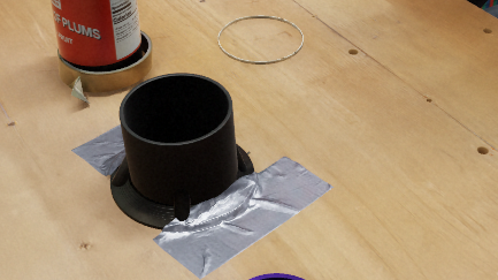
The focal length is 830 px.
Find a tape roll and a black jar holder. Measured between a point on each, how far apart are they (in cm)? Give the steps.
Tape roll: pixel (81, 77), depth ≈ 69.3 cm
Black jar holder: pixel (200, 149), depth ≈ 54.9 cm
Gap in the image plane ≈ 11.2 cm
Depth gap = 69.3 − 54.9 = 14.4 cm
Total distance = √(gap in the image plane² + depth gap²) = √(11.2² + 14.4²) = 18.2 cm
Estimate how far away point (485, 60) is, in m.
0.73
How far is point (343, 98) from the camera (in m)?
0.69
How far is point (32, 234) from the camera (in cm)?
56.7
